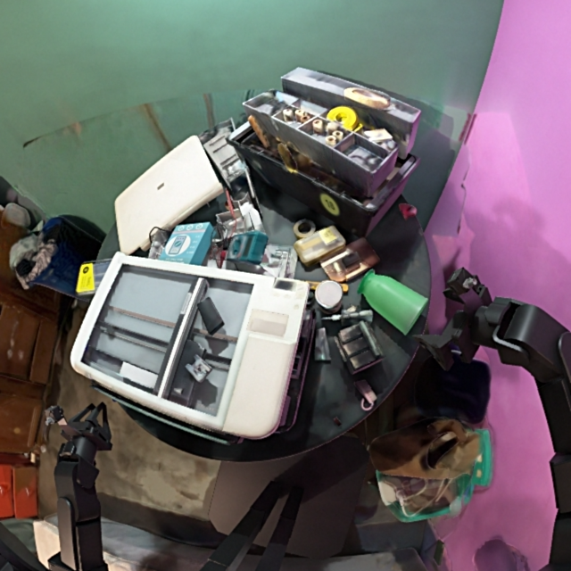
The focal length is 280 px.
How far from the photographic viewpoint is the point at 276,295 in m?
0.456

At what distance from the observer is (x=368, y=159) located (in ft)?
1.664

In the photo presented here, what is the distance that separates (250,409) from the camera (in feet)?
1.205

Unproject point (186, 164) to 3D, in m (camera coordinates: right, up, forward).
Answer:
(-0.277, 0.340, 0.715)

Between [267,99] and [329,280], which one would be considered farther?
[267,99]

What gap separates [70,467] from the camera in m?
0.316

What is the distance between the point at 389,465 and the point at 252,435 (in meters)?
0.635

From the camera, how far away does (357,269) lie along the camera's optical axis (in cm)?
59.5

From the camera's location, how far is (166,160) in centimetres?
75.5

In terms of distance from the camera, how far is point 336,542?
830 mm

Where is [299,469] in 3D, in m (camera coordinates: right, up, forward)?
(0.057, -0.757, 0.995)

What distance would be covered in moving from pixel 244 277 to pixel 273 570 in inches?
23.61

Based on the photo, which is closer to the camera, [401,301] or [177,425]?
[177,425]

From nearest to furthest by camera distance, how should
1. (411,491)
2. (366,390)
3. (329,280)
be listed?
(366,390) < (329,280) < (411,491)

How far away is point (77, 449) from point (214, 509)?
914 millimetres

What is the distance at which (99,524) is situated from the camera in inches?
11.80

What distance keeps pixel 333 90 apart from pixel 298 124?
124 millimetres
